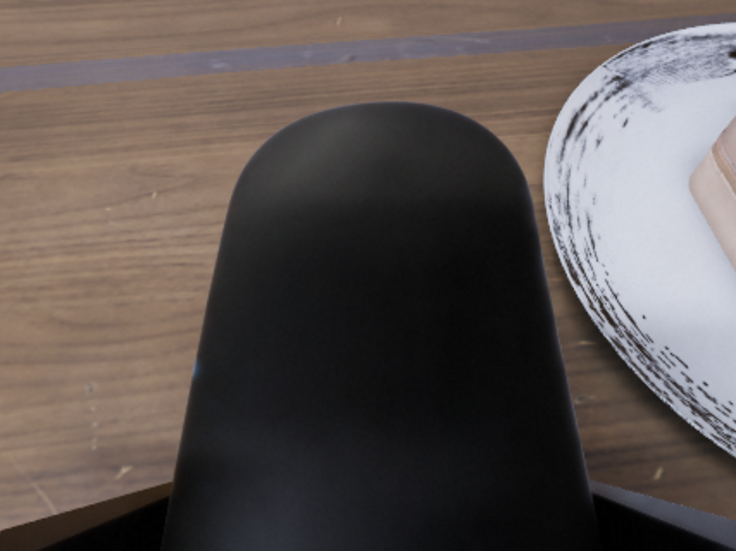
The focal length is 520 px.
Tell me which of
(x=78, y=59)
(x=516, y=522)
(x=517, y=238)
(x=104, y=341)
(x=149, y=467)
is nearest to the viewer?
(x=516, y=522)

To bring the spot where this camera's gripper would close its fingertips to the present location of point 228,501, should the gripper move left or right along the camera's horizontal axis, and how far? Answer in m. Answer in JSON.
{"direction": "left", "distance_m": 0.019}

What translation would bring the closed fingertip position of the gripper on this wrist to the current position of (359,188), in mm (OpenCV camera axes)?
(-3, -58, 3)

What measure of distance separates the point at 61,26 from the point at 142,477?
0.28 meters

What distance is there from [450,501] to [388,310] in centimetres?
2.9

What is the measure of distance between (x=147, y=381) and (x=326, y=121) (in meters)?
0.15

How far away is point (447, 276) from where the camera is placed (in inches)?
3.34

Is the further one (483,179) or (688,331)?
(688,331)

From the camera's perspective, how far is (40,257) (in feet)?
0.79

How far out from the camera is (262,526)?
0.07 m

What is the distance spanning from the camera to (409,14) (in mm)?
319

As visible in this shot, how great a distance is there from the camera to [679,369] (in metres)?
0.20

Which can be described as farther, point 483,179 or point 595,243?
point 595,243

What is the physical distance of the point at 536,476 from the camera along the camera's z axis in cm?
7.0

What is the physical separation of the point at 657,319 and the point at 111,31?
0.34m

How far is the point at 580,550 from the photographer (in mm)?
67

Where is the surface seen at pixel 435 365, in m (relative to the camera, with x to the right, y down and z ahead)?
(0.010, 0.013, 0.076)

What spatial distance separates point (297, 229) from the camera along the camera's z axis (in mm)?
90

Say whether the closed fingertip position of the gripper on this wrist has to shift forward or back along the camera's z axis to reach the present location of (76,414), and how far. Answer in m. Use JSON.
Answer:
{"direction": "forward", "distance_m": 0.112}

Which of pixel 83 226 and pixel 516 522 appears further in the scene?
pixel 83 226

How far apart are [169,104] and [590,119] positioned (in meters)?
0.22

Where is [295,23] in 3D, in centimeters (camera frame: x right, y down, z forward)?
(-4.4, -15.5, 31.8)

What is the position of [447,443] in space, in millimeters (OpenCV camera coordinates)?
(11, 23, 70)

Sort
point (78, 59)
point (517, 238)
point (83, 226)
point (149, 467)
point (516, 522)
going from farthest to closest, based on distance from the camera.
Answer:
1. point (78, 59)
2. point (83, 226)
3. point (149, 467)
4. point (517, 238)
5. point (516, 522)

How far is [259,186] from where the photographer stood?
3.86 inches

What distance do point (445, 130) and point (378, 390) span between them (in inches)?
2.28

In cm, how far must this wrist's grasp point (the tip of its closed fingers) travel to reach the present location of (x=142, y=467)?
13.5
